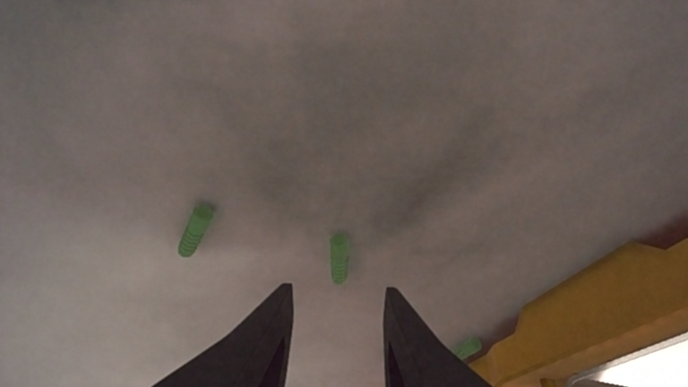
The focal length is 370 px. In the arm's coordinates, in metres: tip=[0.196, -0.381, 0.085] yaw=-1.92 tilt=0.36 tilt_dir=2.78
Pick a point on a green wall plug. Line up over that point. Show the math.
Green wall plug: pixel (340, 272)
Going straight down, the gripper lands at: (341, 258)
Gap right in the picture: about 0.000 m
Gap up in the picture: about -0.009 m
Picture right, in the arm's axes = (cos(yaw), sin(yaw)) = (cos(-1.92), sin(-1.92)) = (-0.342, -0.940)
Picture up, in the arm's axes = (-sin(yaw), cos(yaw)) = (0.940, -0.342)
Move = gap right * picture right + gap up * picture up = 0.000 * (-0.342, -0.940) + (-0.009) * (0.940, -0.342) = (-0.008, 0.003) m
Target = tip + move = (0.196, -0.381) + (-0.008, 0.003) = (0.188, -0.378) m
Distance to move = sqrt((-0.008)^2 + 0.003^2) = 0.009 m
Lined up to begin with (within 0.02 m)? 0.009 < 0.02, so yes
